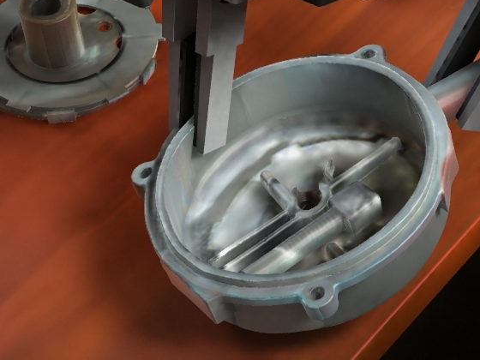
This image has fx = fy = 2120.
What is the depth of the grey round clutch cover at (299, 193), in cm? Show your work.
Actual span ≈ 12.7 cm
Opposite edges: (145, 221), (458, 166)
Span in pixels = sqrt((458 - 145)^2 + (221 - 166)^2) = 318 px
Distance = focal length * actual span / span in pixels = 2120 * 12.7 / 318 = 84.7 cm
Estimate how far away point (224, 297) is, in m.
0.807
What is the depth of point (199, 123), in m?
0.860
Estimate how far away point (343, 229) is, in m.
0.842
